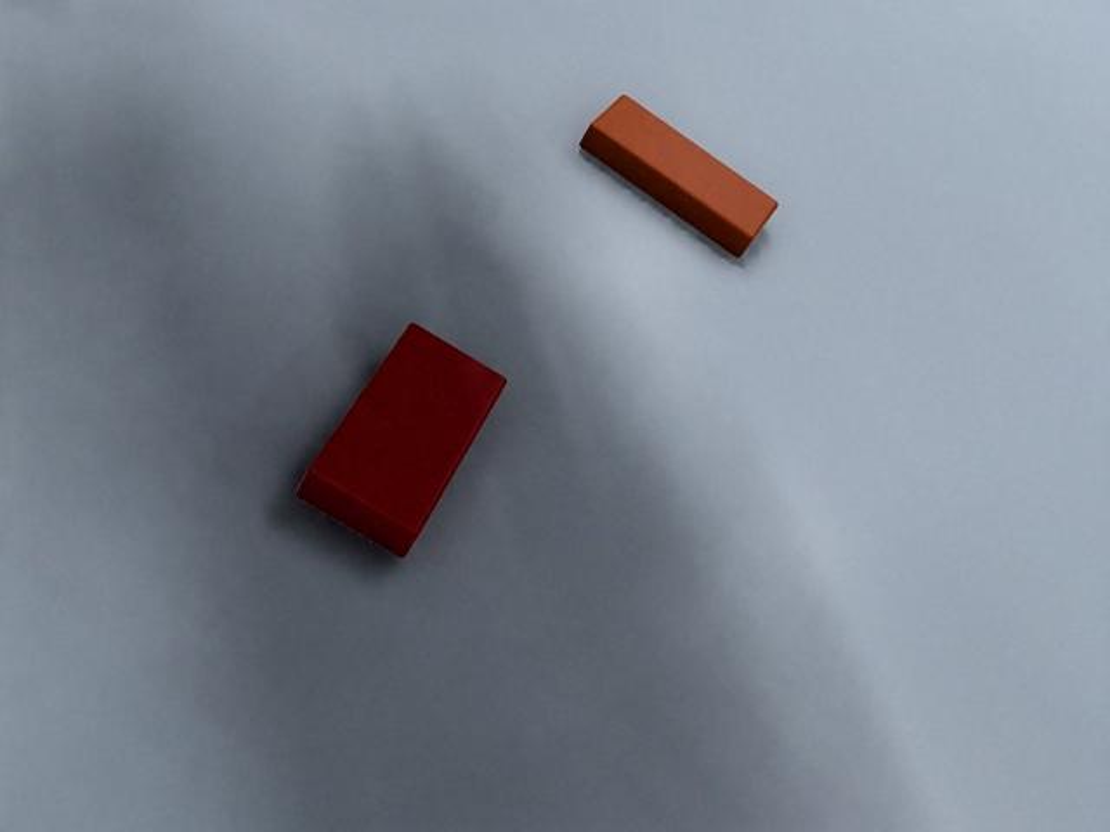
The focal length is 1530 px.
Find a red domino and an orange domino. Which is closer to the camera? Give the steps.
Red domino: at (385, 444), depth ≈ 23.9 cm
Orange domino: at (687, 174), depth ≈ 33.1 cm
Depths: 23.9 < 33.1
Closer: red domino
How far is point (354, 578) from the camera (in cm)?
22.9
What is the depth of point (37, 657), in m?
0.198
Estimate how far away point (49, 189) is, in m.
0.254
